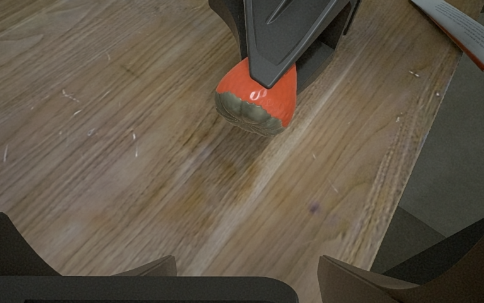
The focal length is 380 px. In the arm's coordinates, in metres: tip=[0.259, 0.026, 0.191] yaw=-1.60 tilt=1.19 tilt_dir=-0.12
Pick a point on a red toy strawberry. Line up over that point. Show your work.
Red toy strawberry: at (239, 111)
Where the gripper would land: below the picture
Gap right in the picture ≈ -0.006 m
Gap up in the picture ≈ 0.070 m
Picture right, in the arm's axes = (cos(yaw), sin(yaw)) = (cos(-1.60), sin(-1.60)) = (-0.029, -1.000)
Picture up, in the arm's axes = (-sin(yaw), cos(yaw)) = (1.000, -0.029)
Move = gap right × picture right + gap up × picture up = -0.006 × (-0.029, -1.000) + 0.070 × (1.000, -0.029) = (0.070, 0.004) m
Target = tip + move = (0.259, 0.026) + (0.070, 0.004) = (0.329, 0.030) m
Distance to move = √(0.070² + 0.004²) = 0.070 m
Already lined up (within 0.02 m)? 0.070 ≥ 0.02, so no
